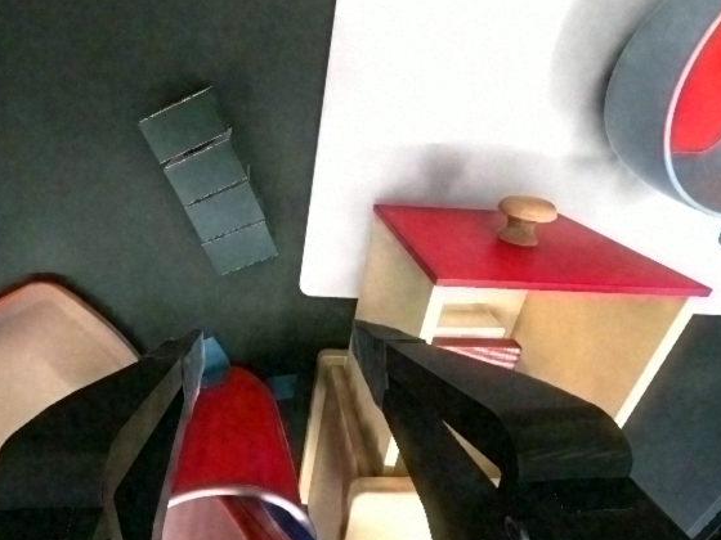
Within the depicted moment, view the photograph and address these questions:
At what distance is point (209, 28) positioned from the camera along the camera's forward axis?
17.7 cm

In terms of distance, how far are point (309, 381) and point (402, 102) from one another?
0.679 feet

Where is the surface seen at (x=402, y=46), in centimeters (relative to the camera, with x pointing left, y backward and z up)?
(-1.6, -20.4, 11.5)

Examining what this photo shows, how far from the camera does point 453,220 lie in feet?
0.76

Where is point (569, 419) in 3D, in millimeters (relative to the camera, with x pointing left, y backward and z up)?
(-32, -81, -25)

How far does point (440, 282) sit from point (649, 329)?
112 millimetres

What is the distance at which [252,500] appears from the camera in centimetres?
19.0

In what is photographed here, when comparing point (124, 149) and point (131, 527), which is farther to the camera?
point (124, 149)

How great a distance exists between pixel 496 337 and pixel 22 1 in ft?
1.05

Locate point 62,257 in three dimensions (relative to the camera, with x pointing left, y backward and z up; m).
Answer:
(0.191, -0.208, 0.007)

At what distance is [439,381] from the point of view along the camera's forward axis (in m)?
0.10

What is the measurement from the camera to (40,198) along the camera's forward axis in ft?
0.61

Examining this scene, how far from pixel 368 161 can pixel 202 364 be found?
15.0 cm

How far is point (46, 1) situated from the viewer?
148mm

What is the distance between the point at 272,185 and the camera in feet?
0.74

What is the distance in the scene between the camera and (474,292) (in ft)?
0.93

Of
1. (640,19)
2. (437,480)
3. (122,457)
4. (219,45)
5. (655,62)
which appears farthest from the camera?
(640,19)

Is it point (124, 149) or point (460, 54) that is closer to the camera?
point (124, 149)

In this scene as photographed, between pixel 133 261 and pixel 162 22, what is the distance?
139 millimetres

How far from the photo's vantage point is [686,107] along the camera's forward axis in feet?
0.82

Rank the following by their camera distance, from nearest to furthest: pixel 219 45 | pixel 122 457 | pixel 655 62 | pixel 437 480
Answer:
1. pixel 122 457
2. pixel 437 480
3. pixel 219 45
4. pixel 655 62

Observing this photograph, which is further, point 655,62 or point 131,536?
point 655,62
